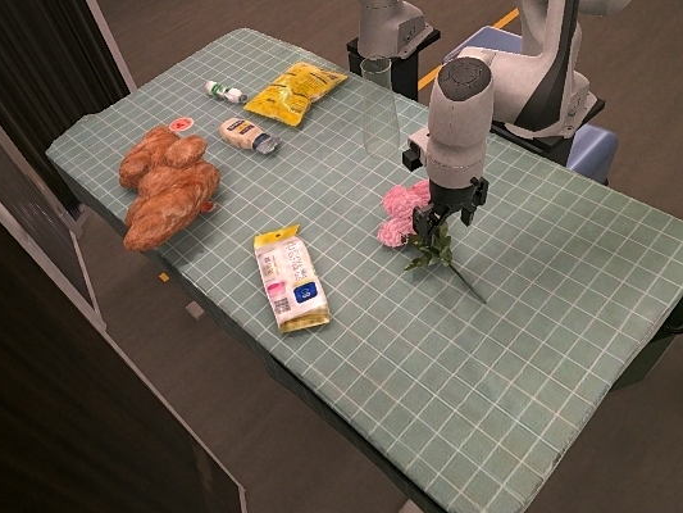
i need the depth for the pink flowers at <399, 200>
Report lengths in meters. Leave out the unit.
1.05

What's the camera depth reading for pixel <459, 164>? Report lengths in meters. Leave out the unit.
0.80

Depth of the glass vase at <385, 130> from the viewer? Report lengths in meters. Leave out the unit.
1.21

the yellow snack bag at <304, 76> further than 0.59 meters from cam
Yes

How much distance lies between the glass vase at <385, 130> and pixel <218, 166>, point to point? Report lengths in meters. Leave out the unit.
0.42

